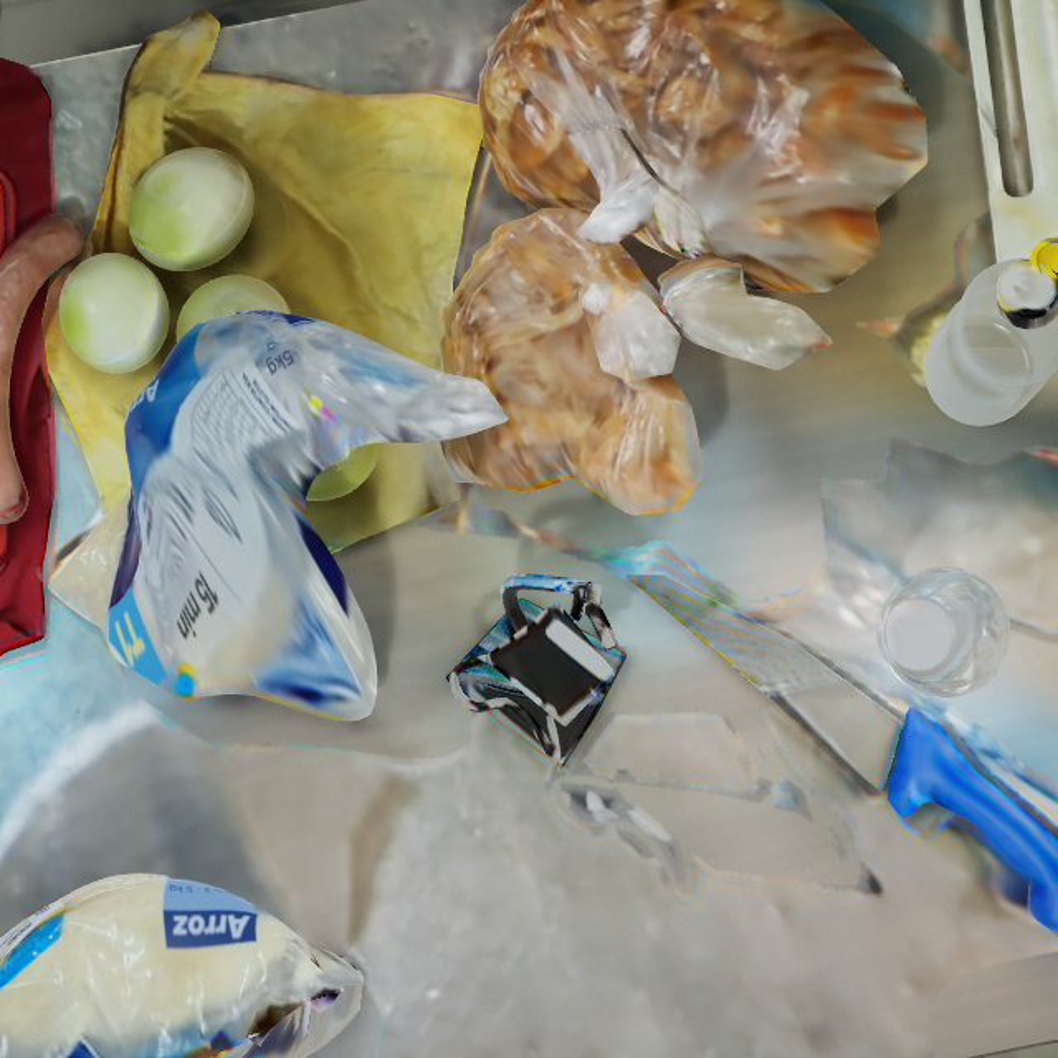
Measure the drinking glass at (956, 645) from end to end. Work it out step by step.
Actual size ≈ 8.0 cm
Edges: (897, 586), (990, 679)
Apparent size = √((990 − 897)² + (679 − 586)²) = 132 px
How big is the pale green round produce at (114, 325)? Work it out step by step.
Actual size ≈ 7.5 cm
Edges: (114, 253), (114, 373)
Apparent size = 373 − 253 = 120 px
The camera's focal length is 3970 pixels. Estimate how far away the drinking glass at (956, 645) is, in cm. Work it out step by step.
Depth = focal length × actual size / apparent size = 3970 × 8.0 / 132 = 240.6 cm
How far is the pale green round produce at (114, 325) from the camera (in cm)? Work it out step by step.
Depth = focal length × actual size / apparent size = 3970 × 7.5 / 120 = 248.1 cm
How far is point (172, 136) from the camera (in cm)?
254.7
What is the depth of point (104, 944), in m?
2.22
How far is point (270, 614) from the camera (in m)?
2.43
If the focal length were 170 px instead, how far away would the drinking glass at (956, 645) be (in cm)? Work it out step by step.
Depth = focal length × actual size / apparent size = 170 × 8.0 / 132 = 10.3 cm
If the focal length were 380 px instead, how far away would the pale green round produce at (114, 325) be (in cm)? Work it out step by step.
Depth = focal length × actual size / apparent size = 380 × 7.5 / 120 = 23.8 cm
